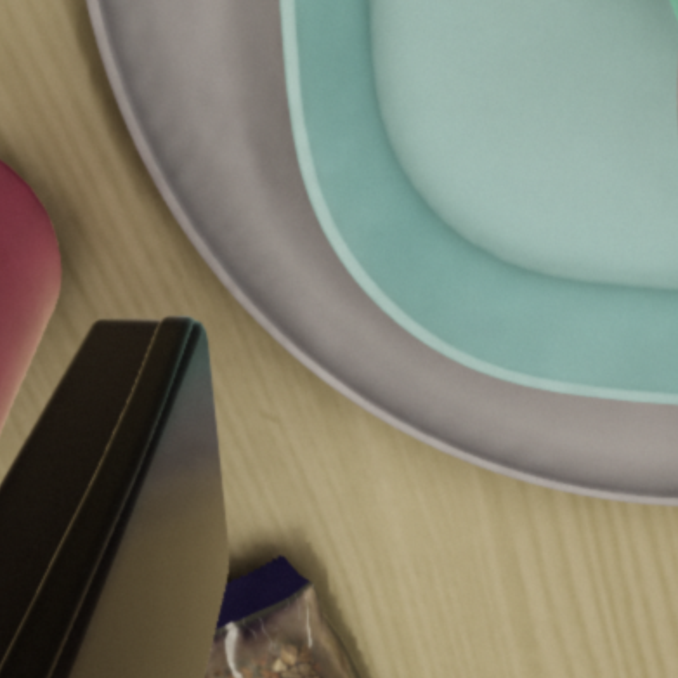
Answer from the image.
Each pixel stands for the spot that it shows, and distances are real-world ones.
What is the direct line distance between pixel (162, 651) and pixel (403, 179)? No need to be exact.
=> 19 cm
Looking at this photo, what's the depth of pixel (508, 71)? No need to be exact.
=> 23 cm
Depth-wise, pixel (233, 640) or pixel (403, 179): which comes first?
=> pixel (403, 179)
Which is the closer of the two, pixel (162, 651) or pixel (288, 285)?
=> pixel (162, 651)
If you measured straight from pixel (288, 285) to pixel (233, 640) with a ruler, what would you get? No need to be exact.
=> 10 cm
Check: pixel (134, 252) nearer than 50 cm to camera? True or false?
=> true
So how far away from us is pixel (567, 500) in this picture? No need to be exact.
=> 29 cm
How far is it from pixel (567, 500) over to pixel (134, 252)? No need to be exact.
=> 12 cm
